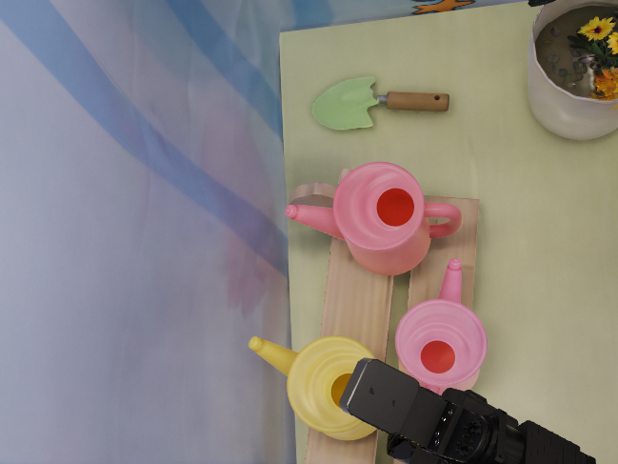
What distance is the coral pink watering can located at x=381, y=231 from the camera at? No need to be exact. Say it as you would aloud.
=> Eighty-six centimetres
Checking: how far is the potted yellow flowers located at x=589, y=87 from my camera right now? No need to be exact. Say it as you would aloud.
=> One hundred four centimetres
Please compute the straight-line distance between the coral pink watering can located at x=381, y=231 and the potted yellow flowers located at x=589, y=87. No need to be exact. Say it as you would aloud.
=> Thirty-seven centimetres
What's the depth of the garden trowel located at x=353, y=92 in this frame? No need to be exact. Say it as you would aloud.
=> One hundred eighteen centimetres
